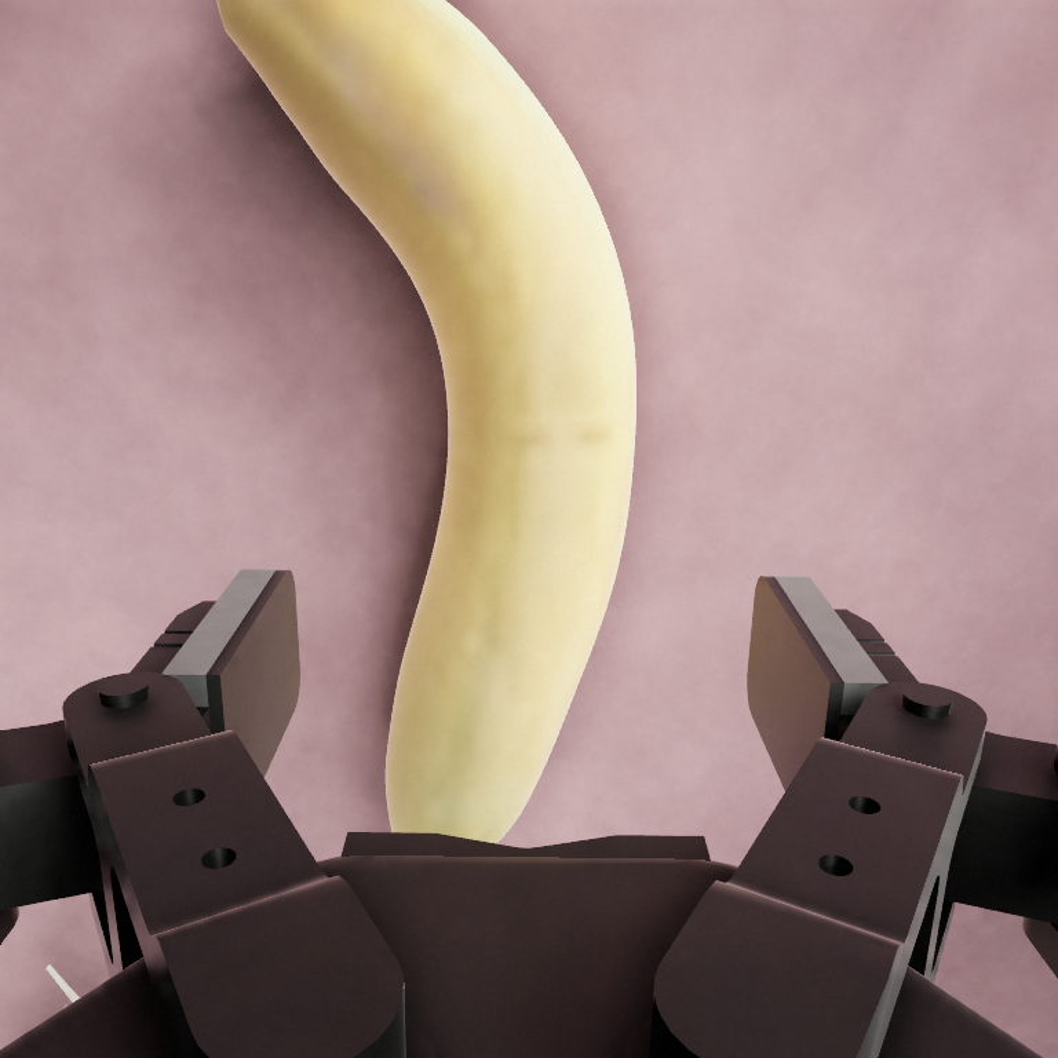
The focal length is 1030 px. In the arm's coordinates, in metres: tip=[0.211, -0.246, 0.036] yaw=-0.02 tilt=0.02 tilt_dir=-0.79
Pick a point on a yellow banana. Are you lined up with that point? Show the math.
Yellow banana: pixel (543, 266)
Going straight down, the gripper lands at: (521, 541)
Offset right in the picture ≈ 0.004 m
Offset up in the picture ≈ 0.050 m
Picture right, in the arm's axes = (cos(yaw), sin(yaw)) = (cos(-0.02), sin(-0.02)) = (1.000, -0.020)
Picture up, in the arm's axes = (-sin(yaw), cos(yaw)) = (0.020, 1.000)
Move = offset right × picture right + offset up × picture up = 0.004 × (1.000, -0.020) + 0.050 × (0.020, 1.000) = (0.005, 0.050) m
Target = tip + move = (0.211, -0.246) + (0.005, 0.050) = (0.216, -0.196) m
Distance to move = √(0.005² + 0.050²) = 0.050 m
Lined up (within 0.02 m)? 0.050 ≥ 0.02, so no
